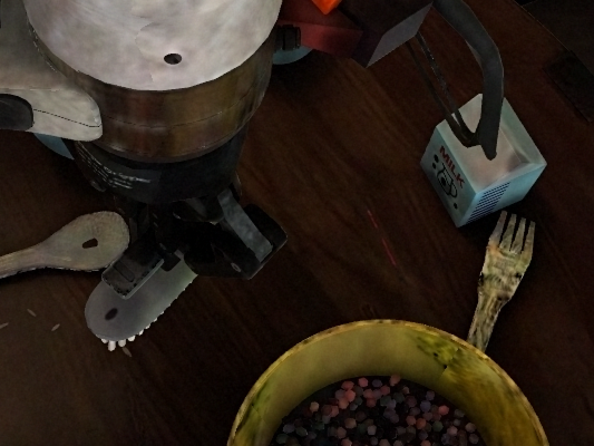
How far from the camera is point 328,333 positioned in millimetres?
607

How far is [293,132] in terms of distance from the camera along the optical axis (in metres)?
0.729

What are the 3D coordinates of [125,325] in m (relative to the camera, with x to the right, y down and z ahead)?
(-0.090, 0.053, 0.590)

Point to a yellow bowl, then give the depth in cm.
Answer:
[506, 411], 61.5 cm

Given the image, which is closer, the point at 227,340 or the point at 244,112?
the point at 244,112

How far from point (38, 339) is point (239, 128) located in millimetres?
295

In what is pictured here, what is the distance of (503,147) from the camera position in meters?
0.656

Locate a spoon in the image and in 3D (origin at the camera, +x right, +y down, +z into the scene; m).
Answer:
(69, 242), at (-0.138, 0.012, 0.682)

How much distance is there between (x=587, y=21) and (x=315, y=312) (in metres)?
1.106

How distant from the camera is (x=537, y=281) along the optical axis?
0.706 m

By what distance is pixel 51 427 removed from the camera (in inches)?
25.17

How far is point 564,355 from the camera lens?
0.688 metres

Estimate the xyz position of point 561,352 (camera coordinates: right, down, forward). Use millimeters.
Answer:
(161, 79, 689)

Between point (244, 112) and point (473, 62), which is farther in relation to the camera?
point (473, 62)

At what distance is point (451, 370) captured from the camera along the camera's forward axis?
24.70 inches

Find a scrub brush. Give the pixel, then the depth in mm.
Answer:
(110,306), 596 mm

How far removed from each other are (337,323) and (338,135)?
0.128 meters

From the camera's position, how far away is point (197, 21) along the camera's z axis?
0.339 meters

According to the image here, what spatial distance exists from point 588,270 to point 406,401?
162 millimetres

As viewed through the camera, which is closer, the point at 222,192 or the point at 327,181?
the point at 222,192

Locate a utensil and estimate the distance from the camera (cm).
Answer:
[512, 265], 68.6 cm

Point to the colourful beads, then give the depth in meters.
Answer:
[412, 415], 0.634 meters
